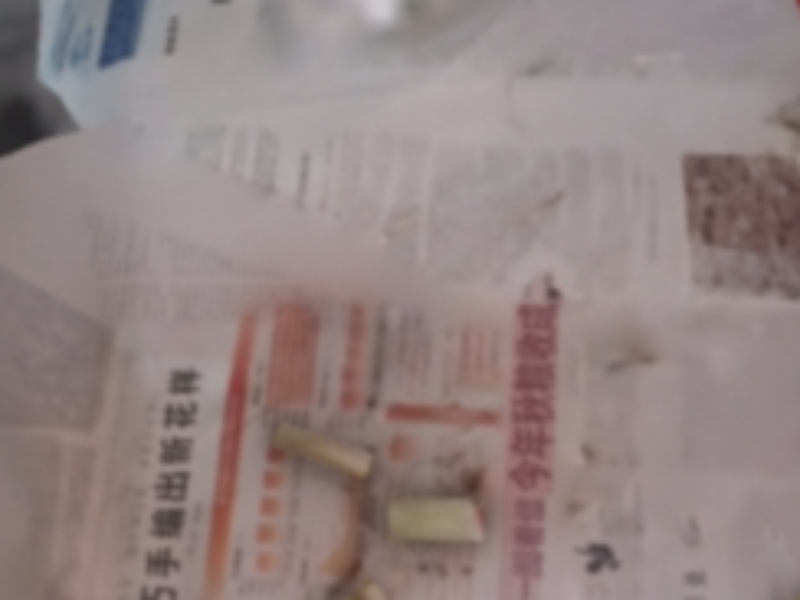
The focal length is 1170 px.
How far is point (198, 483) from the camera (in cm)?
58.4
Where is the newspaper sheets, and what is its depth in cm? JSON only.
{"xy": [385, 270], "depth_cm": 62.0}
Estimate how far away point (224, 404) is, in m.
0.597
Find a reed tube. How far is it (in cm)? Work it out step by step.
Location: (408, 516)
Edge pixels: (390, 516), (481, 520)
Size in the image = sqrt((481 - 390)**2 + (520 - 516)**2) = 91 px
Physical size ~ 4.3 cm
Depth = focal length * physical size / size in the image = 1170 * 4.3 / 91 = 55.3 cm
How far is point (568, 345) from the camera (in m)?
0.603
